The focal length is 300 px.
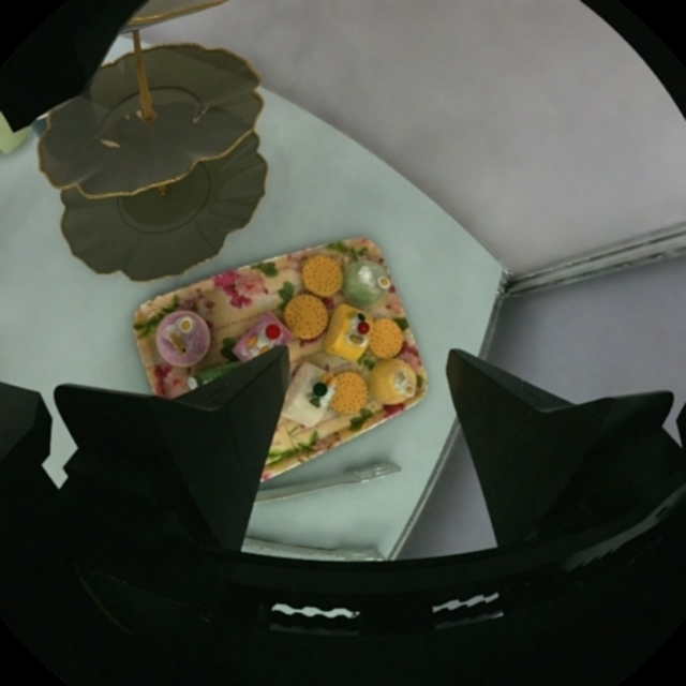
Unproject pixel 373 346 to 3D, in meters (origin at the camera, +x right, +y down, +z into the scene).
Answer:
(0.035, 0.004, 0.348)

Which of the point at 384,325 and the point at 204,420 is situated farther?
the point at 384,325

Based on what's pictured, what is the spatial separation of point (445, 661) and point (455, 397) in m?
0.095

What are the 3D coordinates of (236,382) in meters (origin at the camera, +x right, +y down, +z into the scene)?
(-0.027, 0.010, 0.074)

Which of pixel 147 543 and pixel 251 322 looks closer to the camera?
pixel 147 543

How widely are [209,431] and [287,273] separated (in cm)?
29.3

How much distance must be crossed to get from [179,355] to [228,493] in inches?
8.87

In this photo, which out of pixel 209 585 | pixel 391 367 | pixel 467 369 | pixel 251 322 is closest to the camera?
pixel 209 585

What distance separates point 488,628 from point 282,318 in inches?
12.65

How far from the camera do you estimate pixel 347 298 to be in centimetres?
35.0

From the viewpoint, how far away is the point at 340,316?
0.316m

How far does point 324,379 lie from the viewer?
277mm

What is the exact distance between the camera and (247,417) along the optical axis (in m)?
0.073

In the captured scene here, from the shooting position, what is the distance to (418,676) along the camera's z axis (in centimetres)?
1.1

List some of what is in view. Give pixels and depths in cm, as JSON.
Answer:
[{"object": "yellow round cake", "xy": [398, 385], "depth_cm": 32.6}, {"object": "orange round biscuit", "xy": [326, 274], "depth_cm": 33.5}, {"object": "yellow swiss roll cake", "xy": [357, 336], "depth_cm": 29.9}, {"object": "white swiss roll cake", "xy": [311, 387], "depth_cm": 28.2}, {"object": "green cake", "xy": [359, 279], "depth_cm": 32.7}, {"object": "purple round cake", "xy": [191, 341], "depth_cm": 25.3}]

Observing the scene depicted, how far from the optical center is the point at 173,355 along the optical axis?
0.249m

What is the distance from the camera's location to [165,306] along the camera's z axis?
27.6cm

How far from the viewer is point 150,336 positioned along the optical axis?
0.879 feet
